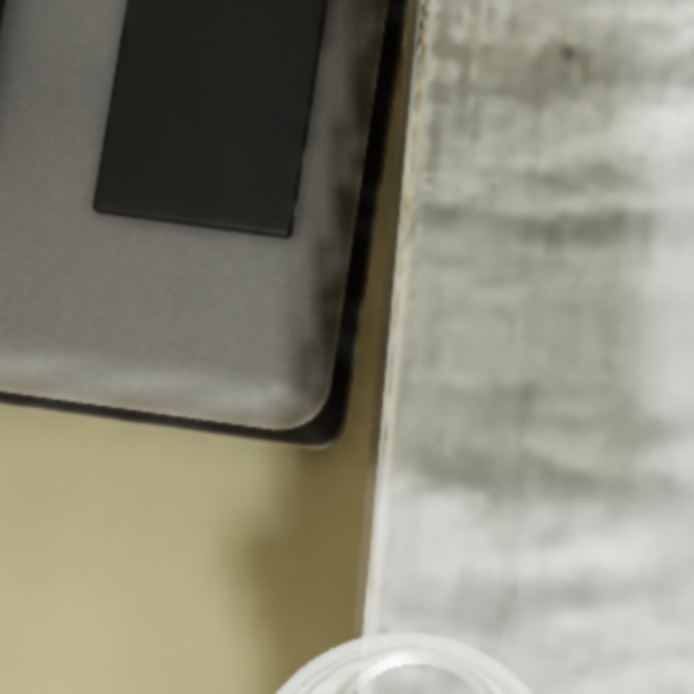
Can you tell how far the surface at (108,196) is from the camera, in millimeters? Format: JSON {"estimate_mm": 786}
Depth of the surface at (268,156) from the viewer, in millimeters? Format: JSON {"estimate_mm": 779}
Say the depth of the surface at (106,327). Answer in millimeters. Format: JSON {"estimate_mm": 777}
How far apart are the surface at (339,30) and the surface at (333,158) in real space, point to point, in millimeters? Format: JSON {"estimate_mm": 98}
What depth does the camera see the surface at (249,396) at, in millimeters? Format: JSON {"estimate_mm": 764}
